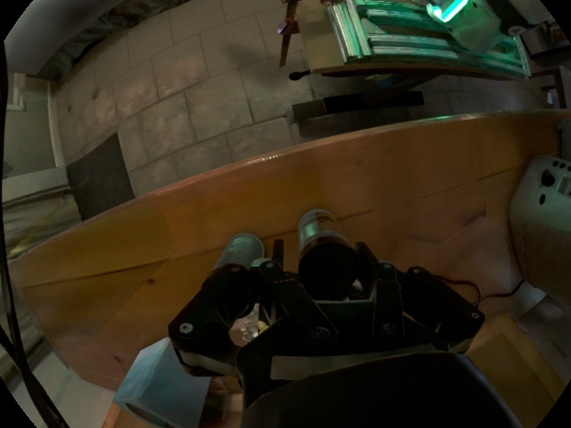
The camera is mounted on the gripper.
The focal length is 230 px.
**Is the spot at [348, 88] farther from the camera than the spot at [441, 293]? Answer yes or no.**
Yes

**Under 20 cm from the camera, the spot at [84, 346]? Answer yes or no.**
No

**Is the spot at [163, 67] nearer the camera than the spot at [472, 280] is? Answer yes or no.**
No

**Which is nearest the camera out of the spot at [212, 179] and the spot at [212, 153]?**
spot at [212, 179]

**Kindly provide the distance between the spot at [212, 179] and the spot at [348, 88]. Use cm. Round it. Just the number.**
103

